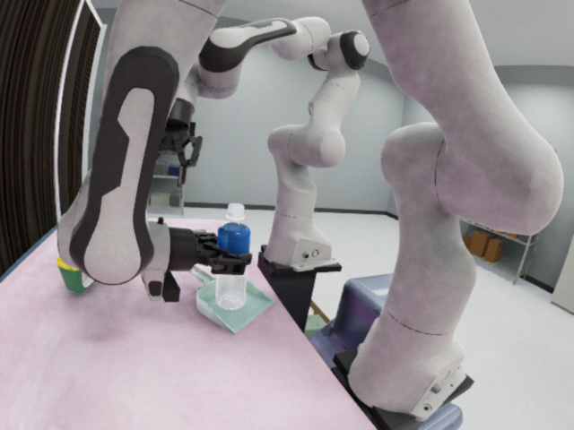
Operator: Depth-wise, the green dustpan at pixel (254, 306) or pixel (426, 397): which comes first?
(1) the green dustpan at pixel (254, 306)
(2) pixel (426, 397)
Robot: 2
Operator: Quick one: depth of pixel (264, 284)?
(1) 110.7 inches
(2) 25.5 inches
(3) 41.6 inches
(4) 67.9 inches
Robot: 2
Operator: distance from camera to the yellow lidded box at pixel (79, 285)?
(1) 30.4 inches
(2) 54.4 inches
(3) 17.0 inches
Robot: 3
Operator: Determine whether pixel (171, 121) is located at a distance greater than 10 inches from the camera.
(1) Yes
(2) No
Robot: 1
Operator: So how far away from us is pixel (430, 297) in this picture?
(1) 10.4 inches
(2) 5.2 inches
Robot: 1
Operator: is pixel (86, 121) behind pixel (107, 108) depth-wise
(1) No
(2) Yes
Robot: 2
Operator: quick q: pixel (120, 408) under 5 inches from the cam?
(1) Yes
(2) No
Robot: 2
